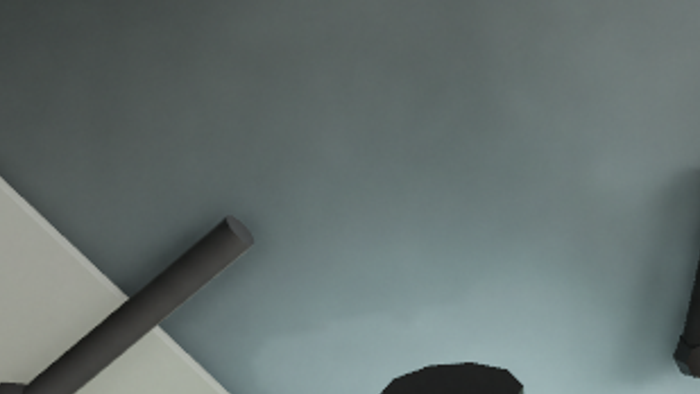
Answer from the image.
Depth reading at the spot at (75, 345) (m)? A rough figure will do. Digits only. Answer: 0.30
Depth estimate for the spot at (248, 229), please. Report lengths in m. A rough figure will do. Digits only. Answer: 0.29
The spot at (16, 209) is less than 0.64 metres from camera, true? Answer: Yes
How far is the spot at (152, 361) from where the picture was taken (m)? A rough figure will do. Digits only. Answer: 0.31
